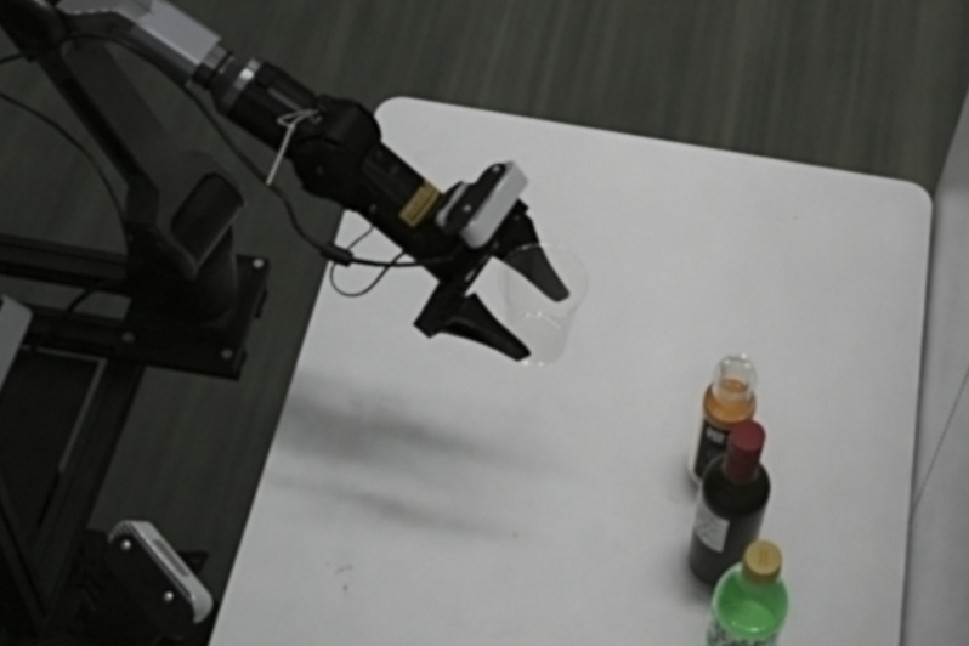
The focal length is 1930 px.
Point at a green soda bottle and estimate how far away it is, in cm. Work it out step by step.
Location: (737, 600)
Edge pixels: (710, 610), (780, 632)
Size in the image = √((780 - 710)² + (632 - 610)²) = 73 px
True size ≈ 6.0 cm
Distance = focal length × true size / size in the image = 1930 × 6.0 / 73 = 158.6 cm
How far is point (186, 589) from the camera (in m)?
1.176
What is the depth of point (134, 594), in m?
1.181
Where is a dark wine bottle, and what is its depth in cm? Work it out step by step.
Location: (721, 540)
Edge pixels: (698, 494), (765, 511)
Size in the image = √((765 - 698)² + (511 - 494)²) = 69 px
True size ≈ 6.0 cm
Distance = focal length × true size / size in the image = 1930 × 6.0 / 69 = 167.8 cm
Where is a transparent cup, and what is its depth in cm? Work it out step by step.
Location: (537, 300)
Edge pixels: (501, 304), (580, 304)
Size in the image = 580 - 501 = 79 px
True size ≈ 6.5 cm
Distance = focal length × true size / size in the image = 1930 × 6.5 / 79 = 158.8 cm
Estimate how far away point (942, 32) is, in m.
3.225
